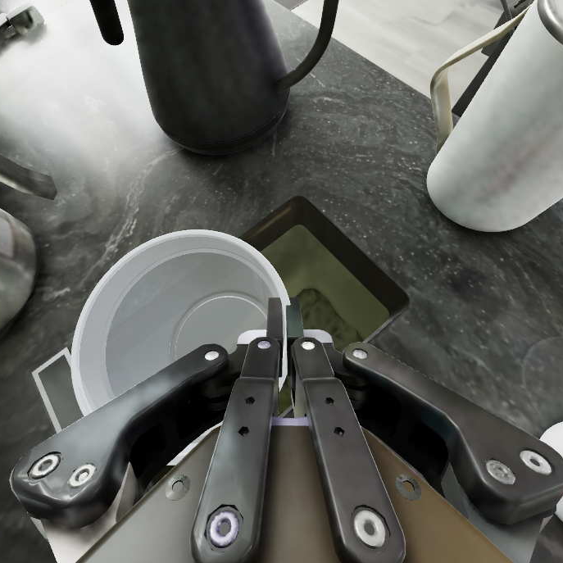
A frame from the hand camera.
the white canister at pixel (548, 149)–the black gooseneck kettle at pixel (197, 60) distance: 24 cm.
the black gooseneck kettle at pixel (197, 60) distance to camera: 21 cm.
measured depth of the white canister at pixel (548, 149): 15 cm.
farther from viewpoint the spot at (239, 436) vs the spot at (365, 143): The spot at (365, 143).
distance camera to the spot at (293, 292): 84 cm.
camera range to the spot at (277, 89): 25 cm.
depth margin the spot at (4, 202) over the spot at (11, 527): 10 cm.
